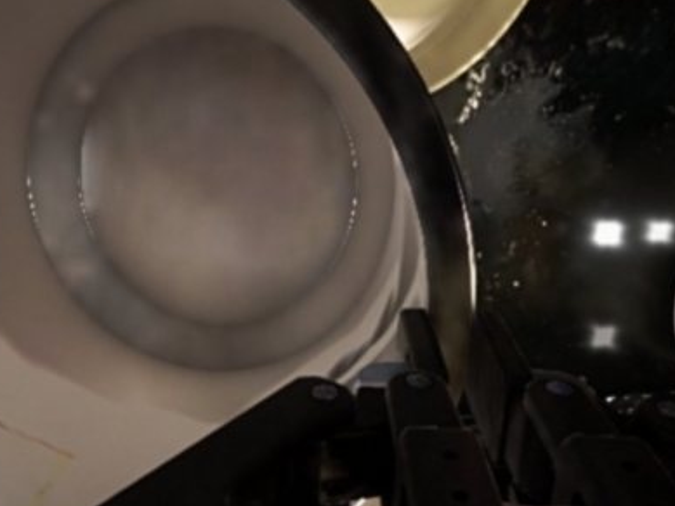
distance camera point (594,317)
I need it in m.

0.577 m, roughly.

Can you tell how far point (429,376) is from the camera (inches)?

4.9 in or so.

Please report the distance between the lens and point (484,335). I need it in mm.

About 151 mm.

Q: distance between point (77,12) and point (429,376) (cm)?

My estimate is 22.4 cm.

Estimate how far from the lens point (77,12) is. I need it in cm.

About 26.2 cm from the camera.

